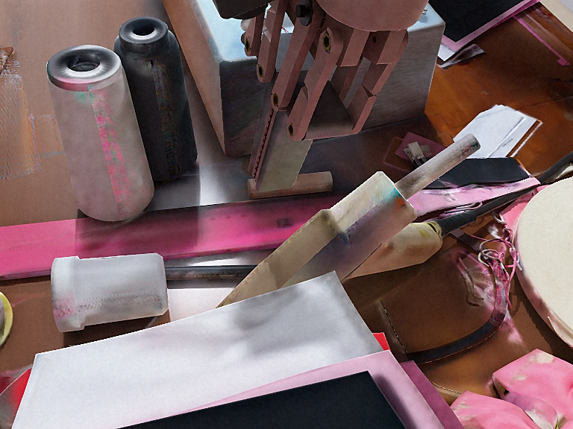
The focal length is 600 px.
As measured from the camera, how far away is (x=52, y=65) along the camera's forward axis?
0.333 metres

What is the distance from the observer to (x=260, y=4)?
0.212 m

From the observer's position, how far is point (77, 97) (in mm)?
328

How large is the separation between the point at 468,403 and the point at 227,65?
9.70 inches

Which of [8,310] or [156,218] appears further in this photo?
[156,218]

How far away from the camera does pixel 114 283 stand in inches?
12.99

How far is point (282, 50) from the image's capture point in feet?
0.892

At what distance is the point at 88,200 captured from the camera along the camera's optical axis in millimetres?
382

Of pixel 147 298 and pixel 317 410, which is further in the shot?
pixel 147 298

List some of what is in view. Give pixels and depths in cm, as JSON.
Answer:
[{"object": "pinkish-grey thread cone", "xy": [104, 148], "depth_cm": 35.3}, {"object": "thin dark rod", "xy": [216, 273], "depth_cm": 37.1}, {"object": "white cylinder", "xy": [113, 296], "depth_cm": 32.9}, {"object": "black cord", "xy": [556, 164], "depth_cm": 45.0}, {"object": "cream glue gun", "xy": [374, 237], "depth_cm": 30.2}]

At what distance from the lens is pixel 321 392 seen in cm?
17.0

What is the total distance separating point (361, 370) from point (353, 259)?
0.417 feet

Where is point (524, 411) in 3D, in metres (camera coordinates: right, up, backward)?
(0.122, -0.101, -0.306)

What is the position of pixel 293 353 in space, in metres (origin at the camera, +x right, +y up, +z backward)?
(0.003, -0.050, -0.214)

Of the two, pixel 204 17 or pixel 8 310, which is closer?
pixel 8 310

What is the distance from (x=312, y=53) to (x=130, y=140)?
0.171 m

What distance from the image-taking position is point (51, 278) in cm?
32.4
